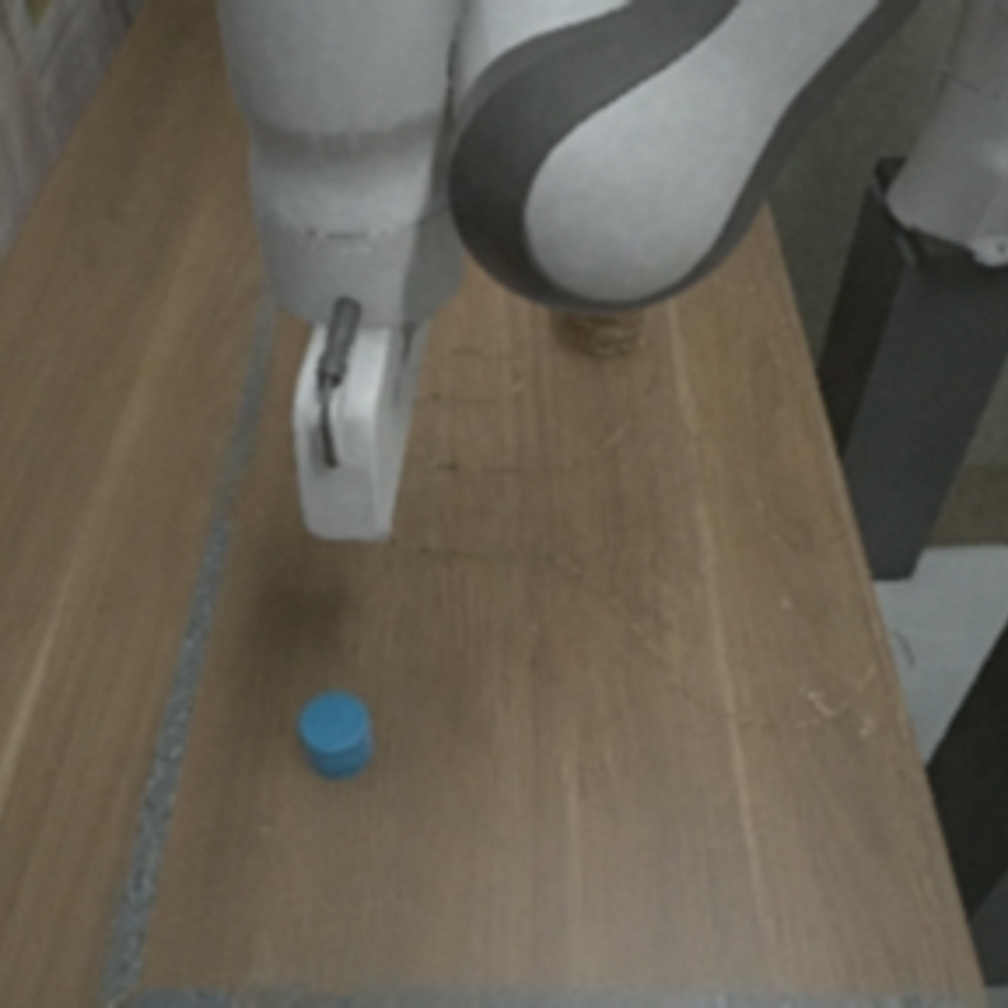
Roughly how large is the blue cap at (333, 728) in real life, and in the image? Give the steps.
True size ≈ 5.1 cm
Opposite edges: (325, 693), (346, 776)
Apparent size = √((346 - 325)² + (776 - 693)²) = 86 px
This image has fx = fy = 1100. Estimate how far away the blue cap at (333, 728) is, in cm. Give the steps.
Distance from the camera = focal length · true size / apparent size = 1100 · 5.1 / 86 = 65.2 cm
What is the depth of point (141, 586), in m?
0.763
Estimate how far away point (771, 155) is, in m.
0.340
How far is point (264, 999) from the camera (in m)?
0.579
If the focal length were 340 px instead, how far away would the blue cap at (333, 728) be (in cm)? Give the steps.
Distance from the camera = focal length · true size / apparent size = 340 · 5.1 / 86 = 20.2 cm
